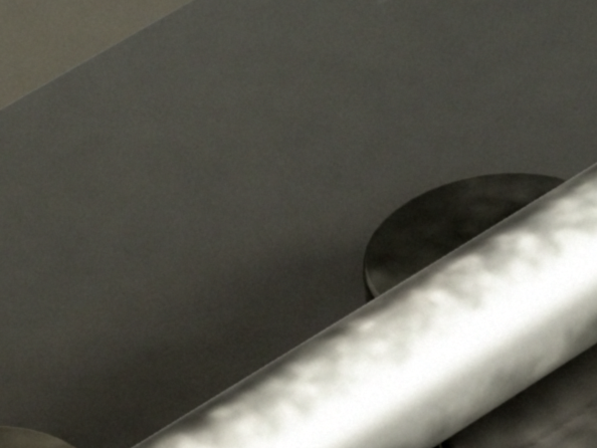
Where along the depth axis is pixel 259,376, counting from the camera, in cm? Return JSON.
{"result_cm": 56.1}
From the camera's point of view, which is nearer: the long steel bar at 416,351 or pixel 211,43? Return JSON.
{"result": "long steel bar at 416,351"}
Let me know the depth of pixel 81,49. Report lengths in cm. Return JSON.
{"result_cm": 77.3}
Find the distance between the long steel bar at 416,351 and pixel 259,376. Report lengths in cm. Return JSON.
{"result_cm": 2.2}
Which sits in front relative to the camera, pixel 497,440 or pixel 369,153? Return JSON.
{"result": "pixel 497,440"}
